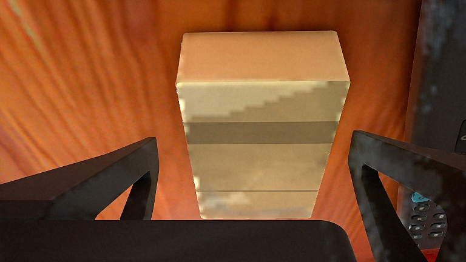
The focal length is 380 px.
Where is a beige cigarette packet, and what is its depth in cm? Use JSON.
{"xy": [238, 142], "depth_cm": 13.2}
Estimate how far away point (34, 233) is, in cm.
6.0
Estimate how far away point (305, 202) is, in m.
0.165
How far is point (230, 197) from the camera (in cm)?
16.2
